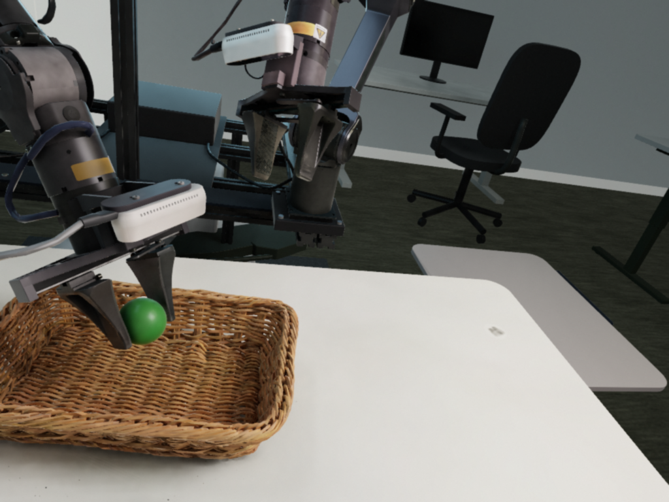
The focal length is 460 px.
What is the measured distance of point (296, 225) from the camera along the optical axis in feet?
2.45

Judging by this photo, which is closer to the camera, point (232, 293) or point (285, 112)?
point (285, 112)

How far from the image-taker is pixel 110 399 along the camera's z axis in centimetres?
45.6

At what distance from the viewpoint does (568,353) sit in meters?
1.16

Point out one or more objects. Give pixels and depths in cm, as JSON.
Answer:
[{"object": "brown wicker basket", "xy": [254, 427], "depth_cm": 39.3}, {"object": "green ball", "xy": [147, 327], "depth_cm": 42.3}]

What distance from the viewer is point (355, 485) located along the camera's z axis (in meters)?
0.44

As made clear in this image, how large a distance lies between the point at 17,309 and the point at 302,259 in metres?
1.78

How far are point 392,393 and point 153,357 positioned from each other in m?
0.28

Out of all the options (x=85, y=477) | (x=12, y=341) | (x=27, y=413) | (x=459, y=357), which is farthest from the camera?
(x=459, y=357)

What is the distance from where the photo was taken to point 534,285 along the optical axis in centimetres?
143.4

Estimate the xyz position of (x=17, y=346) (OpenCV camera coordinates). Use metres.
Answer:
(-0.319, 0.096, 0.465)

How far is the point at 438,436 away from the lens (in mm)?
512

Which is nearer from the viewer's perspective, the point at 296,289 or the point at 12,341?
the point at 12,341

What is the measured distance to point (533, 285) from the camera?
1437mm

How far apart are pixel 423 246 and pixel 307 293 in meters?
0.90

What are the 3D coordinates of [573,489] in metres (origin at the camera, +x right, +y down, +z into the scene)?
(0.251, 0.250, 0.485)

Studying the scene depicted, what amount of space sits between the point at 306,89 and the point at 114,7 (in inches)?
15.06

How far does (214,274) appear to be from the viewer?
69.8cm
